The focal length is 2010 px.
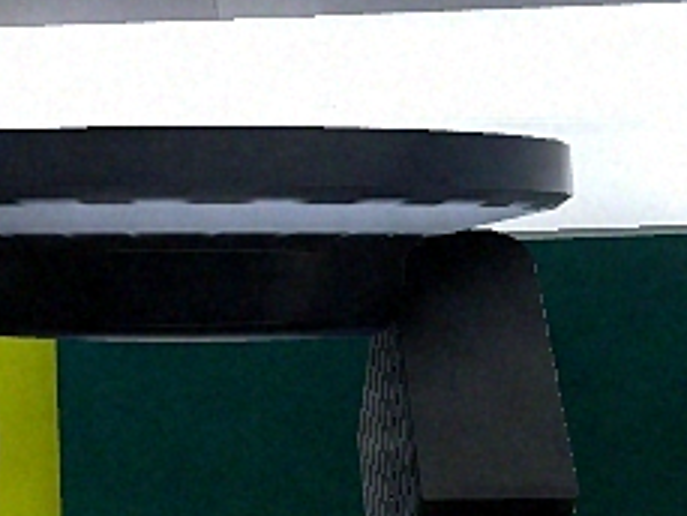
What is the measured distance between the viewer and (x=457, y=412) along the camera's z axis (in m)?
0.101

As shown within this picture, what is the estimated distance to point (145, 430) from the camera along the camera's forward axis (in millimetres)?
254

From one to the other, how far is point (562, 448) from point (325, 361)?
15.3 cm

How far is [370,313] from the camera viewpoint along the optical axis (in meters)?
0.102

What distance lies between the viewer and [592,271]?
0.249 metres

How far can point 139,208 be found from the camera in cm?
8.9

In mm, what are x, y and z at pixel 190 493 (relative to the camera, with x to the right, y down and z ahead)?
(-20, 30, 260)

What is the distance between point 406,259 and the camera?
10.8cm

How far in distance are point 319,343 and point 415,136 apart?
6.31 inches

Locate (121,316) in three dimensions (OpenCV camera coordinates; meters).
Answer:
(-0.011, 0.003, 0.096)

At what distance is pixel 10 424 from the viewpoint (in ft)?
0.825

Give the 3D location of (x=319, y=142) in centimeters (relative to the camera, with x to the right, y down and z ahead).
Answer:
(-0.1, -0.5, 8.9)

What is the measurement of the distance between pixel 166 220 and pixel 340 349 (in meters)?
0.160

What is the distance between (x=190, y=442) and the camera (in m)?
0.256

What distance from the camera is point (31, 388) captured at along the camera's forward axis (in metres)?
0.249
